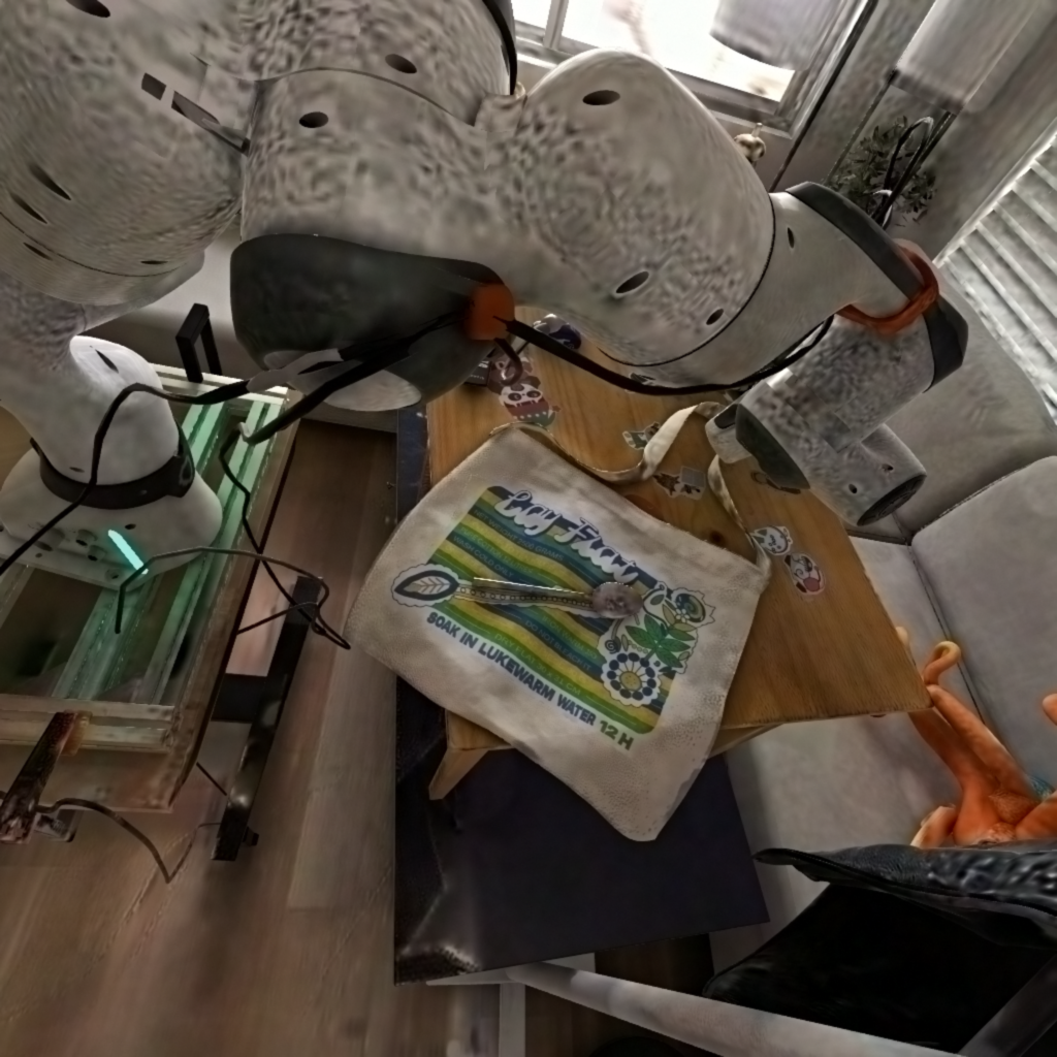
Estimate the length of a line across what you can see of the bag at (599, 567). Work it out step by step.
True size ~ 34.3 cm
Edges: (455, 467), (737, 664)
Size in the image = sqrt((737 - 455)**2 + (664 - 467)**2) = 344 px
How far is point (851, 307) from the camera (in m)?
0.403
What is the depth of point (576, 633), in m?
0.530
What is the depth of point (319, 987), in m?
1.071
